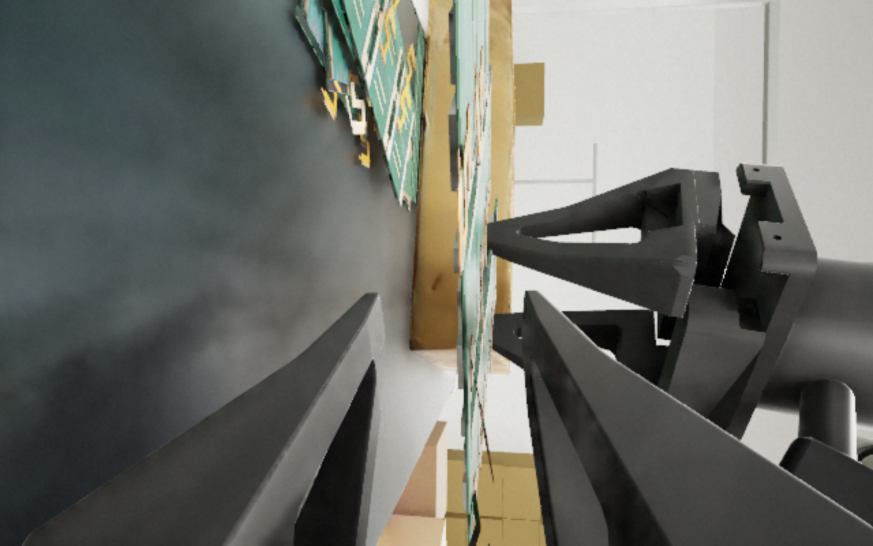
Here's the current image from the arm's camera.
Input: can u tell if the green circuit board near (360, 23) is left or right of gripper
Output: left
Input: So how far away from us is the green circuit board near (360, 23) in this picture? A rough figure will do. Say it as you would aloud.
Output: twenty-five centimetres
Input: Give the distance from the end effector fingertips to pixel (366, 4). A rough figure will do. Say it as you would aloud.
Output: twenty centimetres
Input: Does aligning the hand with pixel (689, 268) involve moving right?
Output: yes
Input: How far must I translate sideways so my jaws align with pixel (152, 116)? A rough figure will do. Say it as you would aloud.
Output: seven centimetres left
